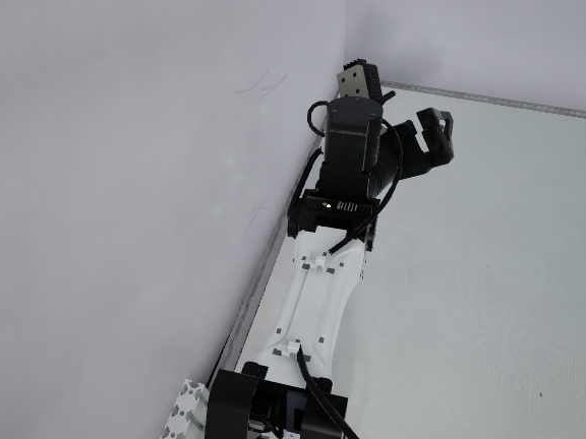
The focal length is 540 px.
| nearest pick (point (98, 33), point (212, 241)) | point (98, 33) |
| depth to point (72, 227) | 0.42 metres |
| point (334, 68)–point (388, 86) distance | 0.14 metres |
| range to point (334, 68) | 1.09 metres |
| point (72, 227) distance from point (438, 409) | 0.58 metres |
